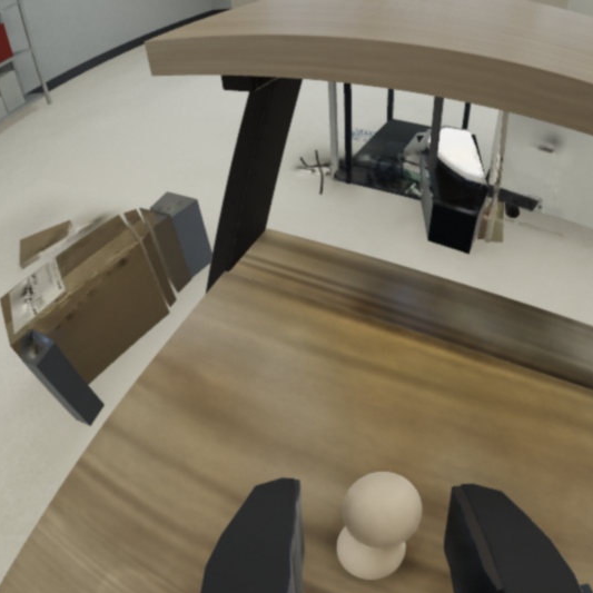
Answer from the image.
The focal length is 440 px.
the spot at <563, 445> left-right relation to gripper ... Right
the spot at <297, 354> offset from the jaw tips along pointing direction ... 10.1 centimetres
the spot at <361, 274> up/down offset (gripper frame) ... Up by 4.7 centimetres
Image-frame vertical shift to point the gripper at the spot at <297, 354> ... Up
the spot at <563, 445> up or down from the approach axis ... Down
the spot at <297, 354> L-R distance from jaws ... Left by 3.1 centimetres
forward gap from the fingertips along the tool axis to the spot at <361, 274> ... 14.7 centimetres
